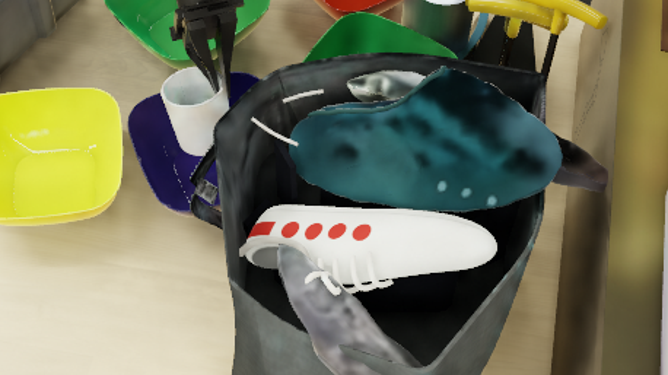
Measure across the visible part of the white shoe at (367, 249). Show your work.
Actual span: about 8.7 cm
Edge pixels: (366, 290), (369, 208)
Span in the image = sqrt((369 - 366)^2 + (290 - 208)^2) = 82 px
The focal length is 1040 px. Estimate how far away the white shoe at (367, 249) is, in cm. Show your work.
Depth = focal length * actual span / span in the image = 1040 * 8.7 / 82 = 110.3 cm
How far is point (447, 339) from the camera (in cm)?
113.5
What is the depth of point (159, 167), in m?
1.380
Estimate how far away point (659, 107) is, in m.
1.109
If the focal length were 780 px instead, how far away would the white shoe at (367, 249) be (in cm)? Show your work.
Depth = focal length * actual span / span in the image = 780 * 8.7 / 82 = 82.8 cm
